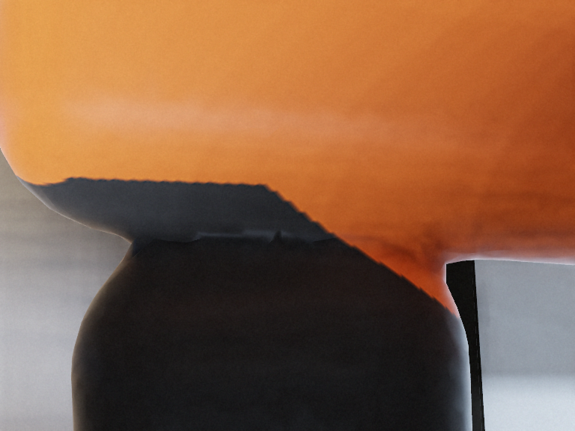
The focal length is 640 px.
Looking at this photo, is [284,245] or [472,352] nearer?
[284,245]

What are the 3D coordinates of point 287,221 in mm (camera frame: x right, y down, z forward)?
(0, 1, 66)

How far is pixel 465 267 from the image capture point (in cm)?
14.5

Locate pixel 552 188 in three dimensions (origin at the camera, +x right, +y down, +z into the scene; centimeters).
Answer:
(2.6, -0.3, 6.2)

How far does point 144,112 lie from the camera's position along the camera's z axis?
6.1cm

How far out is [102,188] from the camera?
6.4cm

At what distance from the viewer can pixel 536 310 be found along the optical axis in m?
0.146

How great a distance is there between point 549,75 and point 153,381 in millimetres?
47

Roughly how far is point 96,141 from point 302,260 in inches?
0.92

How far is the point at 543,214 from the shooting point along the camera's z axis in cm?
6.4

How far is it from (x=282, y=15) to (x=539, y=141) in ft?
0.089

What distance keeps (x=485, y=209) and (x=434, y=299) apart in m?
0.011

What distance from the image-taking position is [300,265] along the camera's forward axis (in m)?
0.065

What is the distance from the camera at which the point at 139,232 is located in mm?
70

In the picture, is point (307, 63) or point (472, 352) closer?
point (307, 63)

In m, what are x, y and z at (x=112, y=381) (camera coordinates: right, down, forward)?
(-0.017, 0.016, 0.062)

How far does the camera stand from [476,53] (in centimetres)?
6.0

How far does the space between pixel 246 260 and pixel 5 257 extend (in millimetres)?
111

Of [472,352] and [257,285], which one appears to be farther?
[472,352]

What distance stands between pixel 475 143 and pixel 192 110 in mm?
27

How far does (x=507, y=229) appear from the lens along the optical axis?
2.57 inches
